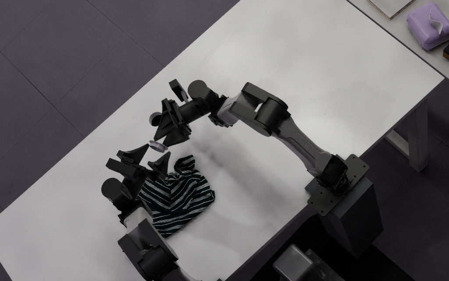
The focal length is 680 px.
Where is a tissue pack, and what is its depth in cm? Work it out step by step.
Location: (434, 22)
Endpoints: (419, 7), (439, 44)
Span in pixels = sqrt((439 - 419)^2 + (44 - 7)^2) = 42 px
Actual span: about 12.7 cm
Distance = focal length * actual span / span in pixels = 680 * 12.7 / 42 = 205.6 cm
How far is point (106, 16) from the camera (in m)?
3.424
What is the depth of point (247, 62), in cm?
222.8
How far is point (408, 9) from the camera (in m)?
2.143
